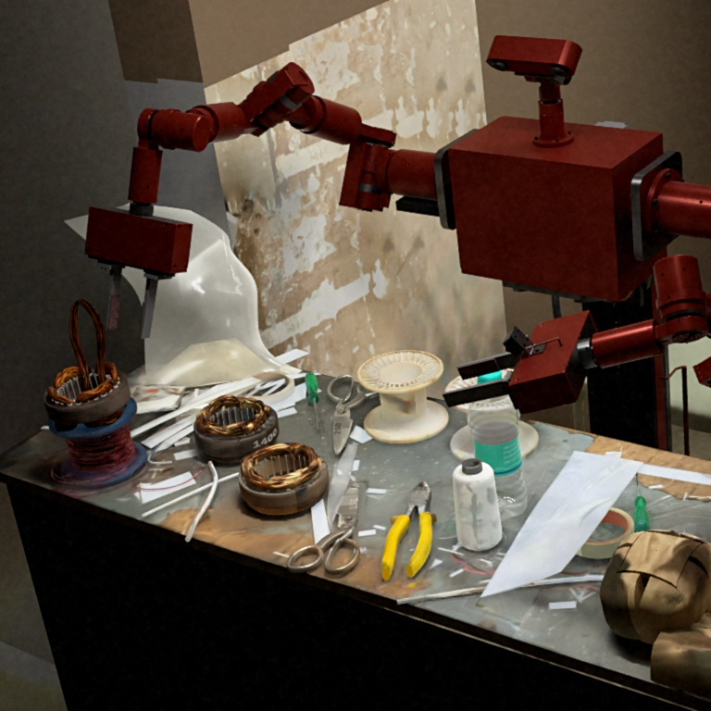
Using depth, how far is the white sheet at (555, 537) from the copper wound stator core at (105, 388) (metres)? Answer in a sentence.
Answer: The distance separating the white sheet at (555, 537) and the copper wound stator core at (105, 388) is roughly 0.74 m.
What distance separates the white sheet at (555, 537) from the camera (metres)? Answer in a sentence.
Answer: From where the picture was taken, the white sheet at (555, 537) is about 2.07 m away.
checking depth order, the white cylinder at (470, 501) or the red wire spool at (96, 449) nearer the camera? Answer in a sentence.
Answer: From the camera's viewpoint, the closer of the white cylinder at (470, 501) and the red wire spool at (96, 449) is the white cylinder.
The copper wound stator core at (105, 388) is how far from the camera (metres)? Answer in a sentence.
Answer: Seen from the camera, the copper wound stator core at (105, 388) lies at a depth of 2.35 m.
